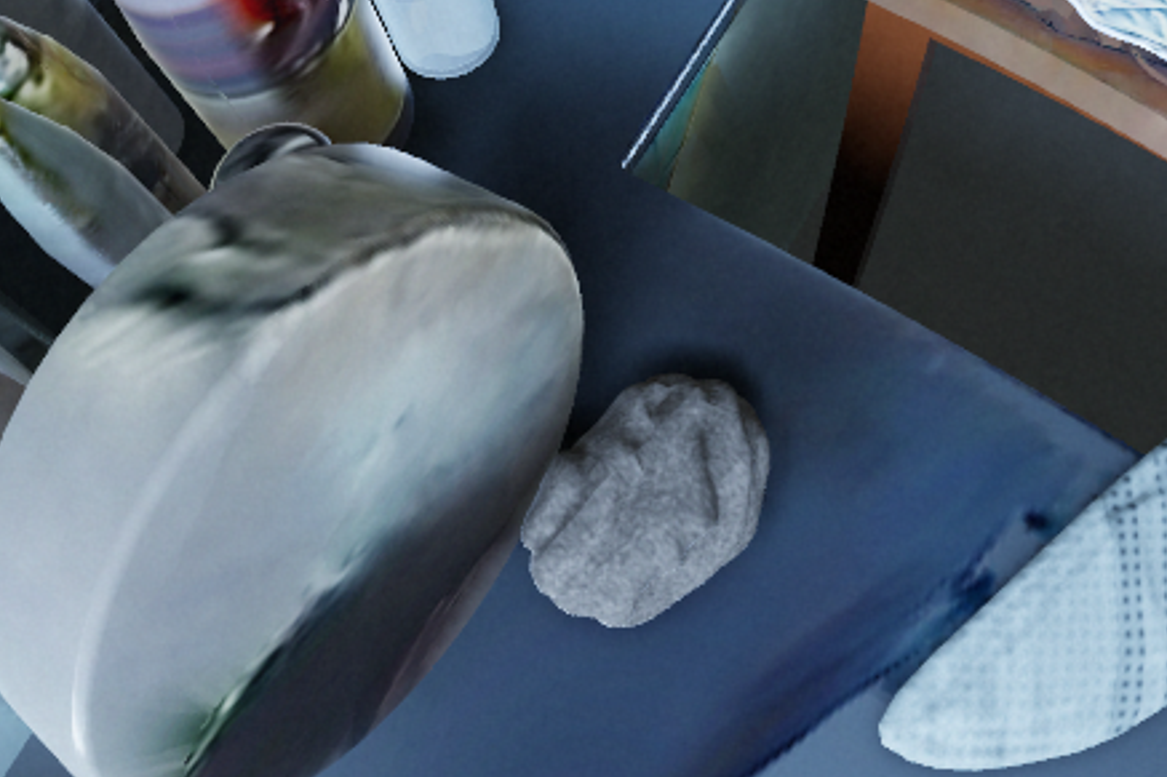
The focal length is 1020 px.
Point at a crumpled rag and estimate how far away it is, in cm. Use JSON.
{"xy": [610, 543], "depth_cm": 46.0}
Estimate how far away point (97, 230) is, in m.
0.437
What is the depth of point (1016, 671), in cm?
41.8
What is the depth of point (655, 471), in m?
0.464
